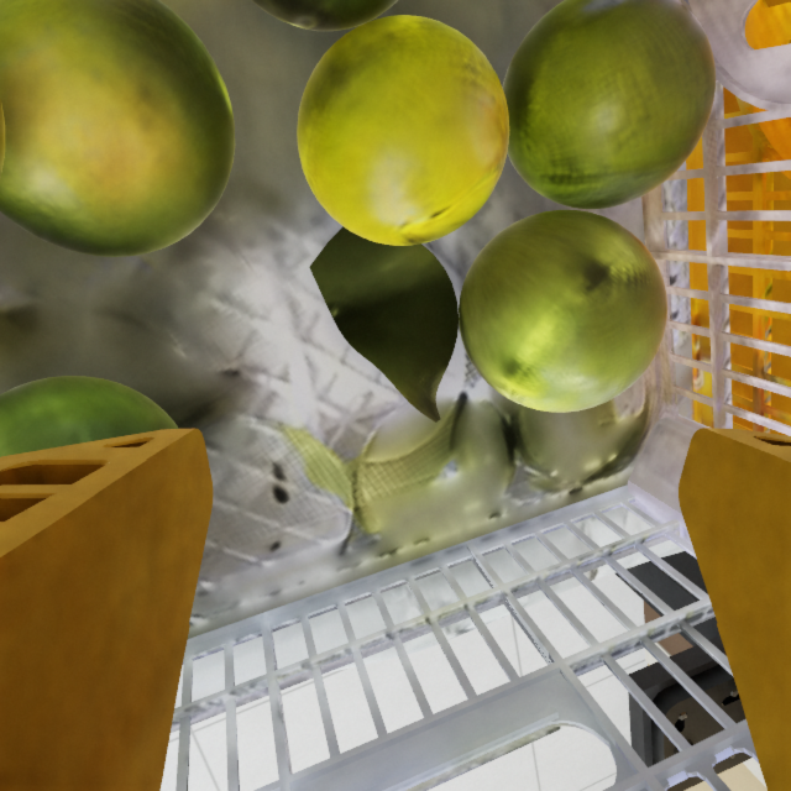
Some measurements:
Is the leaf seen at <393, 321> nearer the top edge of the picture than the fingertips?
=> Yep.
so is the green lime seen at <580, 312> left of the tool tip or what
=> Nope.
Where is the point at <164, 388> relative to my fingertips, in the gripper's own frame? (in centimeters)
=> 8.0 cm left, 3.5 cm down, 8.2 cm forward.
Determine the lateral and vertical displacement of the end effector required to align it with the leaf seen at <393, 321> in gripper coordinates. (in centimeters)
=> 0.9 cm left, 2.4 cm down.
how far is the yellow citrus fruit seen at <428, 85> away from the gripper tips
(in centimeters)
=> 8.7 cm.
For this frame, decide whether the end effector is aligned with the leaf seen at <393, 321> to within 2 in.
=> Yep.
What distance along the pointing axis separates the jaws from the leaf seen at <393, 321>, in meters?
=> 0.107 m.
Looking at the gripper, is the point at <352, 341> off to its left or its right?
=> Left.
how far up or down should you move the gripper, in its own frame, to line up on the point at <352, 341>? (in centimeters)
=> 2.8 cm down.
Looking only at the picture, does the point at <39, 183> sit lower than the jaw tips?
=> Nope.
